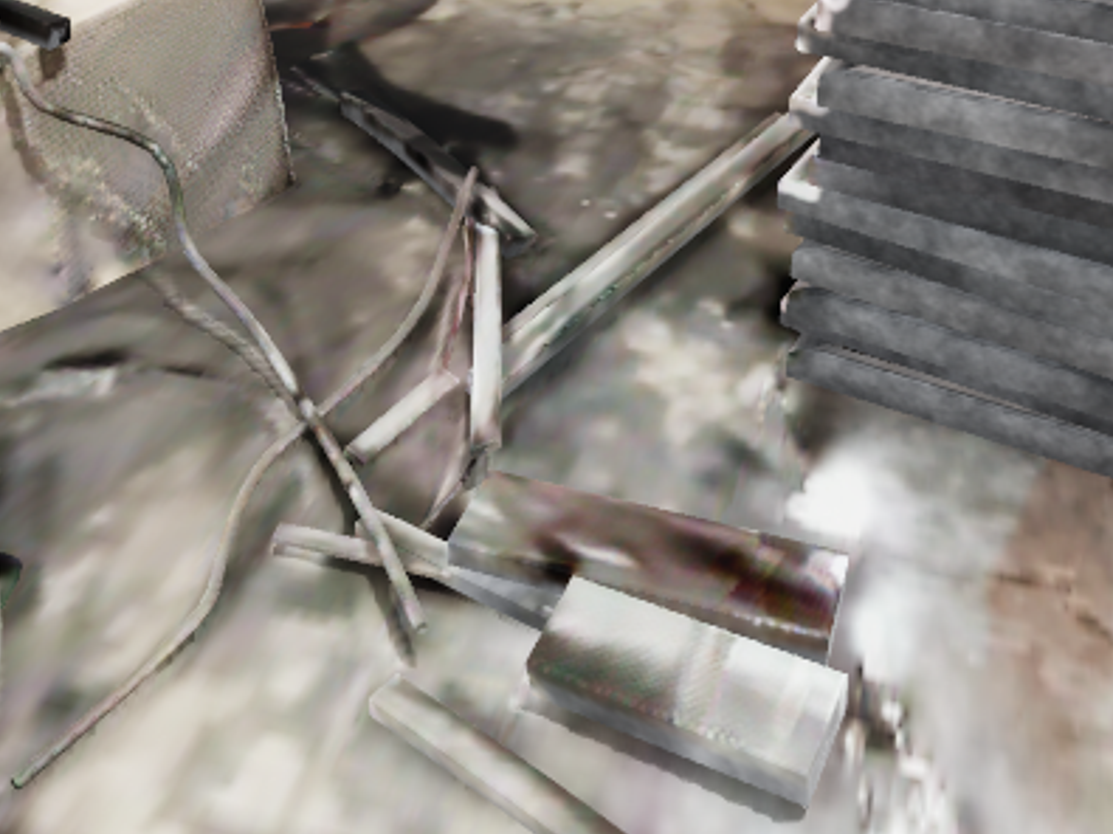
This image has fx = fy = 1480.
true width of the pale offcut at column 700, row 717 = 1.9 inches
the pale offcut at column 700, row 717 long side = 4.5 inches
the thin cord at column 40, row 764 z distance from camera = 21.8 inches
